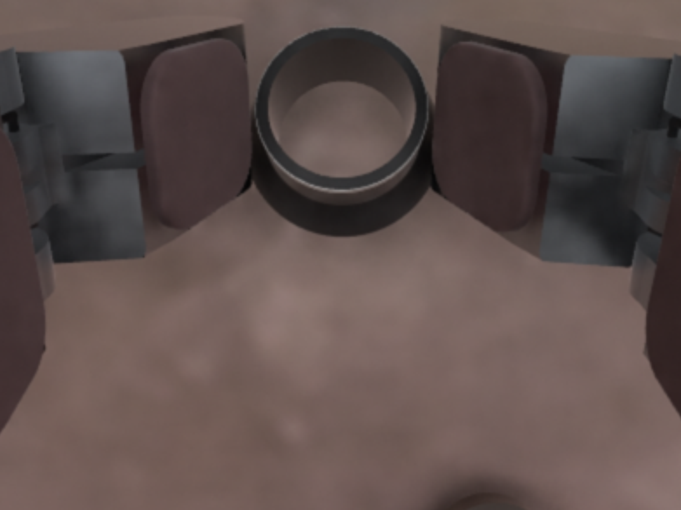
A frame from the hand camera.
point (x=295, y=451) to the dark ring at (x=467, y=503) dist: 4.9cm
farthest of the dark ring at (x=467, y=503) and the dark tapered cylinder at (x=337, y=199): the dark ring
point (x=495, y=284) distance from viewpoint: 19.4cm
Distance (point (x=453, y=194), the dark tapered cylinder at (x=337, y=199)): 2.5cm
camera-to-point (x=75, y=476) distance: 19.1cm
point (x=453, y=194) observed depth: 12.9cm
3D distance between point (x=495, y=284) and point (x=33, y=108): 13.3cm
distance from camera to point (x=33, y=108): 9.9cm
